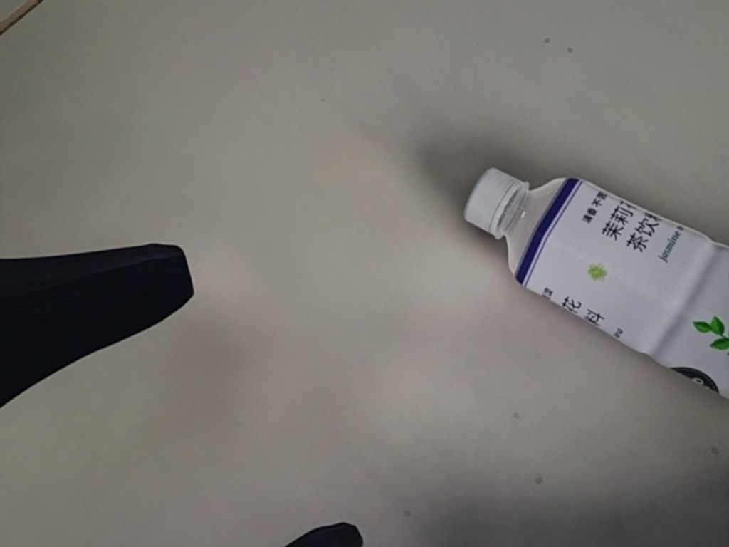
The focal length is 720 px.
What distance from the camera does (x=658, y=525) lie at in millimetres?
341

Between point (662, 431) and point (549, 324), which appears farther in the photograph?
point (549, 324)

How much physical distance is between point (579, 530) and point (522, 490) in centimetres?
3.1

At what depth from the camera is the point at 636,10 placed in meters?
0.43

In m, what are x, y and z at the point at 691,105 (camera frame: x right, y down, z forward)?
(0.185, -0.095, 0.407)

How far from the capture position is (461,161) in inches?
16.36

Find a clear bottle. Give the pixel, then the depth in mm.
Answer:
(673, 276), 315 mm

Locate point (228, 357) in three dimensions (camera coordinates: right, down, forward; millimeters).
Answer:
(-75, 46, 397)

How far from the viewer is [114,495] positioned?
15.02 inches

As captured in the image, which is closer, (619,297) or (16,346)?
(16,346)

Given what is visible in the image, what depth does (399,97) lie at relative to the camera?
435mm

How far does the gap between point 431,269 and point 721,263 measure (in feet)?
0.48

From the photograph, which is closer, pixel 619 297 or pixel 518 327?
pixel 619 297

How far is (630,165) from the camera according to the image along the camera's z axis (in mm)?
400

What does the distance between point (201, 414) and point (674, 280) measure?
0.809ft

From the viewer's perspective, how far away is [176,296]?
0.20 m

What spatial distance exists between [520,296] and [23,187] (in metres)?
0.31

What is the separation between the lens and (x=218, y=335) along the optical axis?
0.40 meters
